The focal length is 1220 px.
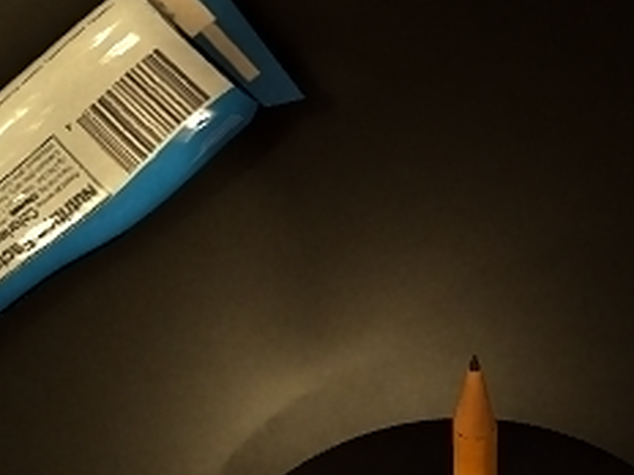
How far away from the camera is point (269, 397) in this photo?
1.031ft

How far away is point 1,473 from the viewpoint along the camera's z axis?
1.070 feet

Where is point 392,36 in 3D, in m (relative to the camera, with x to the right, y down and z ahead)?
(0.018, -0.049, 0.295)

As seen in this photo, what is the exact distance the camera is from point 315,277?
0.31 metres

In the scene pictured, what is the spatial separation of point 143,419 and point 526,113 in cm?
12.3

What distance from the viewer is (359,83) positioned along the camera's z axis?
0.30 metres

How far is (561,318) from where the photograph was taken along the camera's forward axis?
0.30 metres

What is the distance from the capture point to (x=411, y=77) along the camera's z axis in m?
0.30

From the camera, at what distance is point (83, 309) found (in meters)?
0.32

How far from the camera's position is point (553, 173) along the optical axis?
0.30 meters

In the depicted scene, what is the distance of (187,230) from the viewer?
1.016ft

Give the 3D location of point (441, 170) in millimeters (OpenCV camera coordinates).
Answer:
(31, -17, 299)

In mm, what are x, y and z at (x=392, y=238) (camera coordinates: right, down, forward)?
(19, 0, 304)
